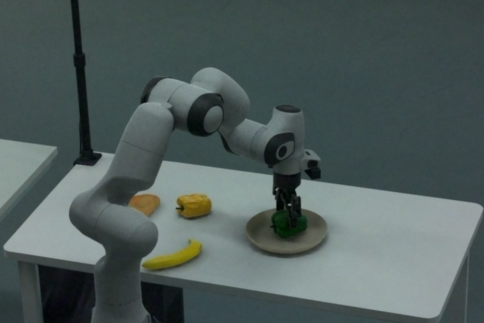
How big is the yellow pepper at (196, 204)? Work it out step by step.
Real size ~ 9.9 cm
Edge pixels: (176, 207), (211, 202)
Size in the image = sqrt((211 - 176)**2 + (207 - 202)**2) = 35 px
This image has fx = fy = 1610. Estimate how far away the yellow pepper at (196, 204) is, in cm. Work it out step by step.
Distance from the camera = focal length * real size / size in the image = 1610 * 9.9 / 35 = 455.4 cm
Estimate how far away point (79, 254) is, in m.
4.320
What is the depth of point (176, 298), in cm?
509.0
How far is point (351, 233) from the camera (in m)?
4.365
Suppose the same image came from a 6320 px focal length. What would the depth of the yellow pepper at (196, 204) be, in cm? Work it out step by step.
Distance from the camera = focal length * real size / size in the image = 6320 * 9.9 / 35 = 1787.7 cm
